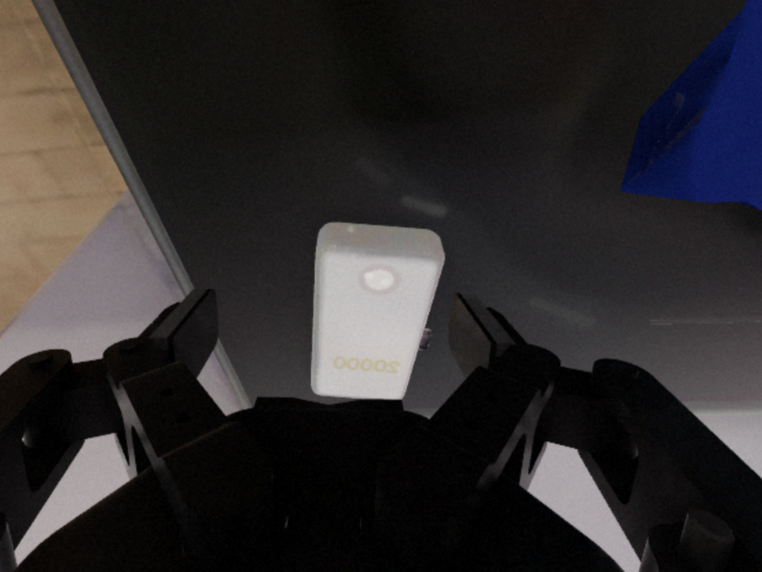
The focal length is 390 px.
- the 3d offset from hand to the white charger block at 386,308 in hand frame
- Right 3.1 cm / down 3.9 cm / forward 8.3 cm
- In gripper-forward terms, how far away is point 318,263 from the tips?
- 7.3 cm
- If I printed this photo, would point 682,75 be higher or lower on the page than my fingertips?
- Higher
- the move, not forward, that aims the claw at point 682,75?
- Right 14.5 cm / up 8.8 cm
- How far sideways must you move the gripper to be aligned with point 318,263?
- Left 1.0 cm
